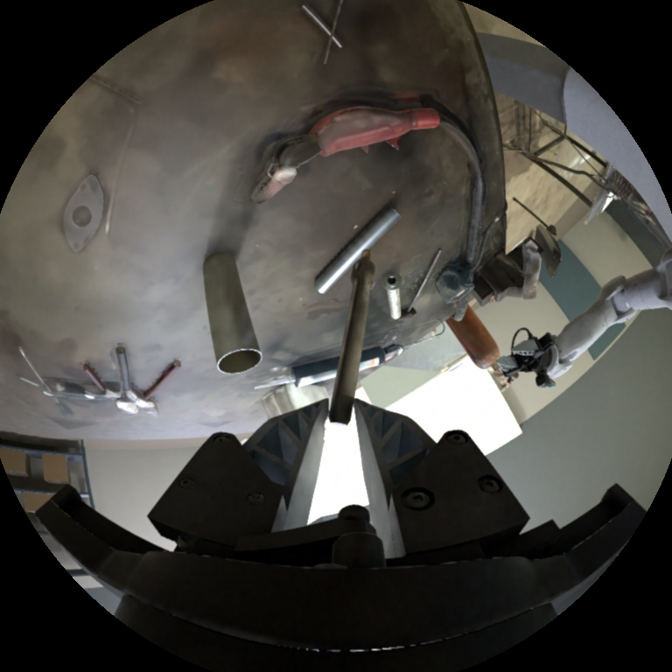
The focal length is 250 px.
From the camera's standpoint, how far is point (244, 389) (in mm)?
572

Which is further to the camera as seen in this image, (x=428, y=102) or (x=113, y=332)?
(x=113, y=332)

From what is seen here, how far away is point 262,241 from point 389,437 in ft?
0.854

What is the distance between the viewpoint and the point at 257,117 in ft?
0.470

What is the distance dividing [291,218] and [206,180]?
10.6 cm

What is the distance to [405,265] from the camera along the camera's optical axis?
0.426 metres

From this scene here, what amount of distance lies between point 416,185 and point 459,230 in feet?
0.576

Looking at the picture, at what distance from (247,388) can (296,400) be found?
0.132m

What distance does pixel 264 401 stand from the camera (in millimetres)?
670

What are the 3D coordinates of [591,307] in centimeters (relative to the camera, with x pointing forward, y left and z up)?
(40.1, -68.1, 7.6)

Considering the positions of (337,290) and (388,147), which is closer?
(388,147)

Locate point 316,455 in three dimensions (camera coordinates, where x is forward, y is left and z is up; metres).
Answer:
(0.077, 0.007, -0.040)

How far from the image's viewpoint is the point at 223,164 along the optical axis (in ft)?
0.549

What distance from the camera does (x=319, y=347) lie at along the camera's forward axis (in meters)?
0.555

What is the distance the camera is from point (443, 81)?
0.480 ft

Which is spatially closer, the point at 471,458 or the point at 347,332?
the point at 471,458

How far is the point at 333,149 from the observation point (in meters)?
0.172
